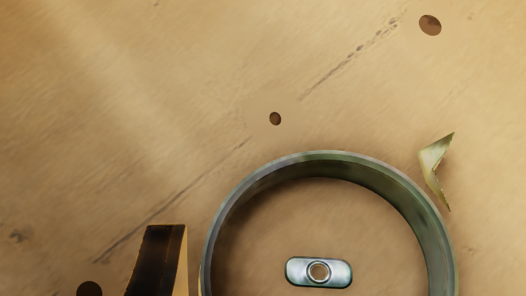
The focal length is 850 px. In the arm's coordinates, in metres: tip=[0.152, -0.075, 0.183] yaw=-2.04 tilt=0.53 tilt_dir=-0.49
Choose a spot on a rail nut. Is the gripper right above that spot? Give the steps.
Rail nut: at (333, 268)
Spot straight below the gripper: (339, 279)
Offset right in the image ~ -0.002 m
Offset up in the image ~ 0.004 m
Image right, in the arm's axes = (cos(yaw), sin(yaw)) = (cos(-2.04), sin(-2.04)) = (-0.452, -0.892)
Image up, in the arm's axes = (-sin(yaw), cos(yaw)) = (0.892, -0.452)
Move = offset right * image right + offset up * image up = -0.002 * (-0.452, -0.892) + 0.004 * (0.892, -0.452) = (0.004, 0.000) m
Target = tip + move = (0.152, -0.075) + (0.004, 0.000) = (0.156, -0.075) m
Length of the move = sqrt(0.004**2 + 0.000**2) = 0.004 m
Lined up (within 0.02 m)? 0.004 < 0.02, so yes
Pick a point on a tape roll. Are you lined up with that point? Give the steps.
Tape roll: at (436, 254)
Spot straight below the gripper: (339, 279)
Offset right in the image ~ 0.032 m
Offset up in the image ~ 0.007 m
Image right, in the arm's axes = (cos(yaw), sin(yaw)) = (cos(-2.04), sin(-2.04)) = (-0.452, -0.892)
Image up, in the arm's axes = (-sin(yaw), cos(yaw)) = (0.892, -0.452)
Move = offset right * image right + offset up * image up = 0.032 * (-0.452, -0.892) + 0.007 * (0.892, -0.452) = (-0.008, -0.032) m
Target = tip + move = (0.152, -0.075) + (-0.008, -0.032) = (0.144, -0.107) m
Length of the move = sqrt((-0.008)**2 + (-0.032)**2) = 0.033 m
Lined up (within 0.02 m)? 0.033 >= 0.02, so no
